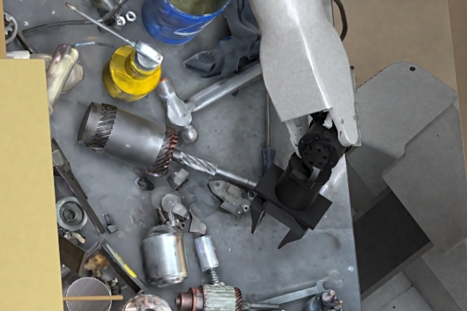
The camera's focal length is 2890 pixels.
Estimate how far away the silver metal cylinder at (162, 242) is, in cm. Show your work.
Physical span ≈ 12.3 cm
Opposite edges: (158, 207), (169, 286)
Span in pixels = √((169 - 158)² + (286 - 207)²) = 80 px
Distance from the camera = focal length × physical span / span in pixels = 2890 × 12.3 / 80 = 444.3 cm
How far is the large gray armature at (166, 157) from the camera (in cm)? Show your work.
Physical span ≈ 7.3 cm
Opposite edges: (159, 176), (177, 131)
Span in pixels = √((177 - 159)² + (176 - 131)²) = 48 px
Distance from the camera = focal length × physical span / span in pixels = 2890 × 7.3 / 48 = 439.5 cm
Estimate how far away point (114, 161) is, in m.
4.266
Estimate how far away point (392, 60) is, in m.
5.518
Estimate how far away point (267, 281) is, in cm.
428.8
